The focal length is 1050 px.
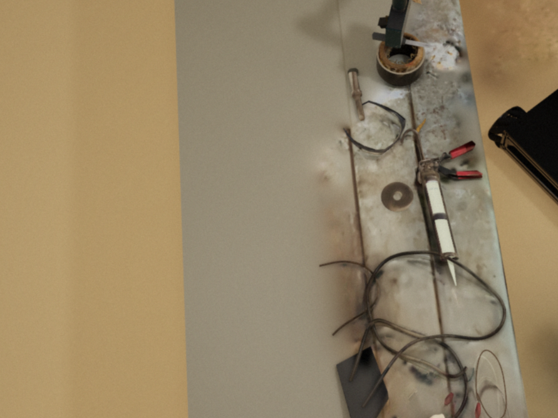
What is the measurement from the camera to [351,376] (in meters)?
2.737

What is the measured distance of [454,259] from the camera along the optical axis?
287.9cm

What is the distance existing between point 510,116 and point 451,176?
98.6 cm

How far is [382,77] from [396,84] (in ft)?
0.158

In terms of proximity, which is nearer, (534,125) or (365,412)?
(365,412)

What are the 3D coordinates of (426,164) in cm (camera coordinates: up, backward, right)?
(12.7, -298.0, 41.9)

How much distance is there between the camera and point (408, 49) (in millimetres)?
3110

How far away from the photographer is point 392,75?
3.050m

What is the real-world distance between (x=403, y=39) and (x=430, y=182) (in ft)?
1.403

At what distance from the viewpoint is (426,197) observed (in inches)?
114.96

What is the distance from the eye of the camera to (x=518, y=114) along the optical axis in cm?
379.5

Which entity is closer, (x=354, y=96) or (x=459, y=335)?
(x=459, y=335)

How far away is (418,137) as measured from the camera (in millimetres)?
3007

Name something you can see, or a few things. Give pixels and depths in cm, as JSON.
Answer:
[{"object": "caulking gun", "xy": [439, 220], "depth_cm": 288.1}, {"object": "dark cables", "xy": [381, 265], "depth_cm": 287.9}, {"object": "brown metal rod", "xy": [353, 75], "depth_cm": 311.5}, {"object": "clear safety glasses", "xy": [397, 117], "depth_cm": 302.6}, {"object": "grinding disc", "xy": [406, 191], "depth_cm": 297.6}]

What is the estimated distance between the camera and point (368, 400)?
2693 millimetres

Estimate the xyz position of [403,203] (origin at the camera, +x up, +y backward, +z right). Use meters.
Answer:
(0.015, -2.961, 0.351)

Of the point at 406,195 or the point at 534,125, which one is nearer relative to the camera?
the point at 406,195

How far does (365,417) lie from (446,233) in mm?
555
